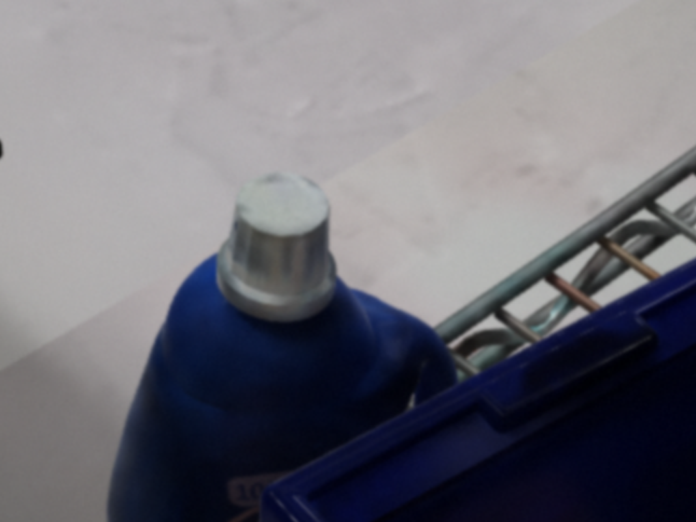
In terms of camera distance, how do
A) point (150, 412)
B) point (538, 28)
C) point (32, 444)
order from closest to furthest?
1. point (150, 412)
2. point (32, 444)
3. point (538, 28)

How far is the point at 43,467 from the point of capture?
1.61m

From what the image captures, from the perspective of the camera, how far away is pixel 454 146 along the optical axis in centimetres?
181.5

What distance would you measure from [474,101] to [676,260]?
19.6 cm

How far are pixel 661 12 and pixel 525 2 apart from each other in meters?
0.10

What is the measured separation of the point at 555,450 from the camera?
508 mm

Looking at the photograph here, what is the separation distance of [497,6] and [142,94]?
0.873 ft

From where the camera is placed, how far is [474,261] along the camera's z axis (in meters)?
1.74

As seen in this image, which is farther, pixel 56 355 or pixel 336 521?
pixel 56 355

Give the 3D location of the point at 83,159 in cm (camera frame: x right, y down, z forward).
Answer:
(-17.7, -6.8, 180.0)

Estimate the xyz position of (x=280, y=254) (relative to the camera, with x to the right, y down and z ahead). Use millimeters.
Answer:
(-14, -1, 553)

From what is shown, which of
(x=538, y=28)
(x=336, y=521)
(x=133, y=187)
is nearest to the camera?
(x=336, y=521)

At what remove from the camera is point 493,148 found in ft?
5.95

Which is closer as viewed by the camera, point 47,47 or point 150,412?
point 150,412

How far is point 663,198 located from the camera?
1.78 m

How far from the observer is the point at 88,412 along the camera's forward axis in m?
1.64

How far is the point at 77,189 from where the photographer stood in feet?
5.84

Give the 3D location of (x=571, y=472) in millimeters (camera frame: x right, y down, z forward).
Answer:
(43, 41, 517)

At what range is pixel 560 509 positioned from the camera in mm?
523

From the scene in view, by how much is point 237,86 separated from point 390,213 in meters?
0.16

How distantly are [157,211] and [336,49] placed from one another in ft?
0.66

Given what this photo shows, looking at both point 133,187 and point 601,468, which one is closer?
point 601,468
